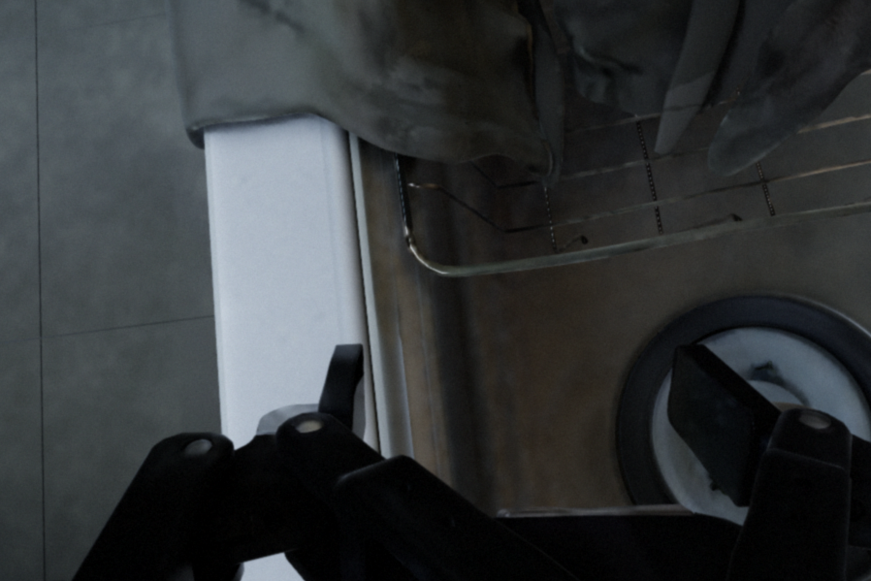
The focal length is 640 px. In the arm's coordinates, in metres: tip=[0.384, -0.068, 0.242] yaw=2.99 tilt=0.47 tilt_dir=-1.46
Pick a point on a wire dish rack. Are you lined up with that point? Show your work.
Wire dish rack: at (627, 248)
Going straight down, the gripper lands at: (496, 364)
Offset right in the picture ≈ 0.048 m
Offset up in the picture ≈ 0.043 m
Picture right, in the arm's axes = (cos(yaw), sin(yaw)) = (cos(2.99), sin(2.99)) = (-0.989, 0.151)
Picture up, in the arm's axes = (-sin(yaw), cos(yaw)) = (-0.151, -0.989)
Move = offset right * picture right + offset up * picture up = 0.048 * (-0.989, 0.151) + 0.043 * (-0.151, -0.989) = (-0.054, -0.035) m
New position = tip + move = (0.384, -0.068) + (-0.054, -0.035) = (0.330, -0.103) m
Distance to move = sqrt((-0.054)^2 + (-0.035)^2) = 0.064 m
Lined up (within 0.02 m)? 0.064 >= 0.02, so no
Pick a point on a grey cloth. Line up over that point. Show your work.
Grey cloth: at (442, 71)
Going straight down, the gripper lands at: (496, 364)
Offset right in the picture ≈ -0.022 m
Offset up in the picture ≈ 0.126 m
Picture right, in the arm's axes = (cos(yaw), sin(yaw)) = (cos(2.99), sin(2.99)) = (-0.989, 0.151)
Picture up, in the arm's axes = (-sin(yaw), cos(yaw)) = (-0.151, -0.989)
Move = offset right * picture right + offset up * picture up = -0.022 * (-0.989, 0.151) + 0.126 * (-0.151, -0.989) = (0.003, -0.128) m
New position = tip + move = (0.384, -0.068) + (0.003, -0.128) = (0.387, -0.196) m
Distance to move = sqrt(0.003^2 + (-0.128)^2) = 0.128 m
Lined up already (within 0.02 m)? 0.128 >= 0.02, so no
